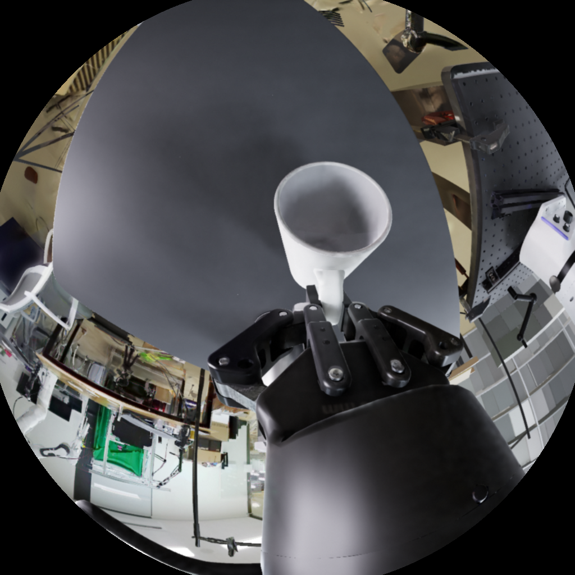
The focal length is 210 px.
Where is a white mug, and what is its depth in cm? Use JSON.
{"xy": [323, 220], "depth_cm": 21.6}
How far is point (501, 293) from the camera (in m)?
0.416
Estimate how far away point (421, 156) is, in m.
0.191
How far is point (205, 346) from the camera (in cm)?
45.9
